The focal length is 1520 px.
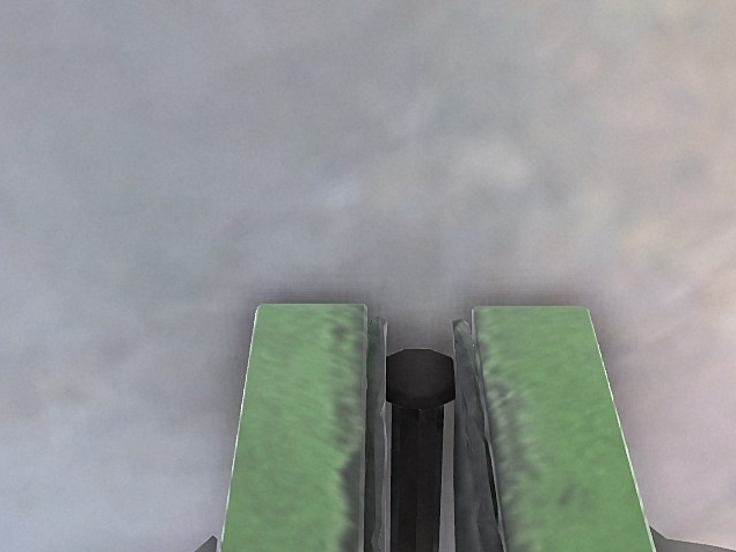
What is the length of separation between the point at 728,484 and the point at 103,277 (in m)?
0.050

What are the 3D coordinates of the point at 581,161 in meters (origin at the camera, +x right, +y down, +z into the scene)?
(0.014, -0.008, 0.101)

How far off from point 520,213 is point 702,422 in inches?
0.92

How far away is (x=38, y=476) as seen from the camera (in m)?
0.113

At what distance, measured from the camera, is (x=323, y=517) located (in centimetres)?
7.2

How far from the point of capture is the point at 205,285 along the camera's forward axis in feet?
0.343

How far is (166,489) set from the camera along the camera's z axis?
114mm

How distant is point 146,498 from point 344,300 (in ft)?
0.076

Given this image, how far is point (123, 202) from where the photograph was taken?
10.1cm

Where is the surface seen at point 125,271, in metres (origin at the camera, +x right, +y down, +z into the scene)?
(-0.016, 0.000, 0.104)

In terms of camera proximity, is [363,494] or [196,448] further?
[196,448]

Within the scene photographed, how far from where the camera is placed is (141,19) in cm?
9.4

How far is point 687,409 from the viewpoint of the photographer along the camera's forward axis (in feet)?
0.368

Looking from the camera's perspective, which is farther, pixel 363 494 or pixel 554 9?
pixel 554 9

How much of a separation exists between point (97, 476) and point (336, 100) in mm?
35

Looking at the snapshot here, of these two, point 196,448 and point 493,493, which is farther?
point 196,448

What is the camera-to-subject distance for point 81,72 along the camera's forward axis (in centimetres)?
9.6

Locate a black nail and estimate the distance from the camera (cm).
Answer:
(418,387), 9.5 cm
